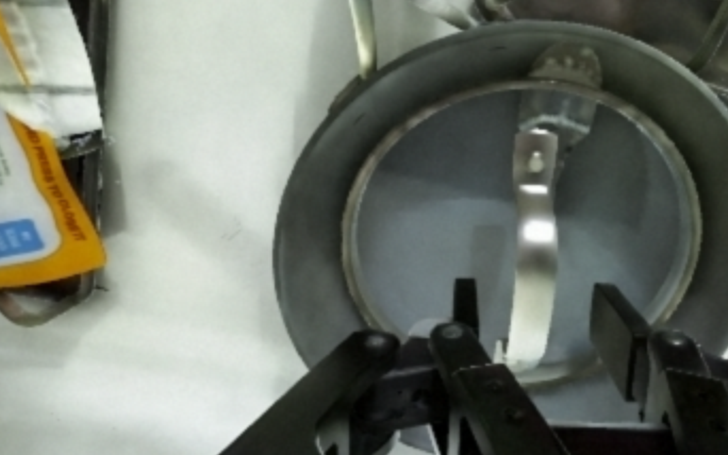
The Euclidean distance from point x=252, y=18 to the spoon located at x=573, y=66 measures 16.1 cm.
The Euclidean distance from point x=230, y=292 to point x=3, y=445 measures 14.0 cm.
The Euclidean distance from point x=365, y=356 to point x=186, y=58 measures 20.6 cm.
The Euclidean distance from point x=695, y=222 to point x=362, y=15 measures 16.4 cm.
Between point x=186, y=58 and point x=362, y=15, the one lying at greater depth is point x=186, y=58.
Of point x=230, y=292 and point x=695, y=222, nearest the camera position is point x=695, y=222.
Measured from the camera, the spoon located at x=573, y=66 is 16.6 cm away.
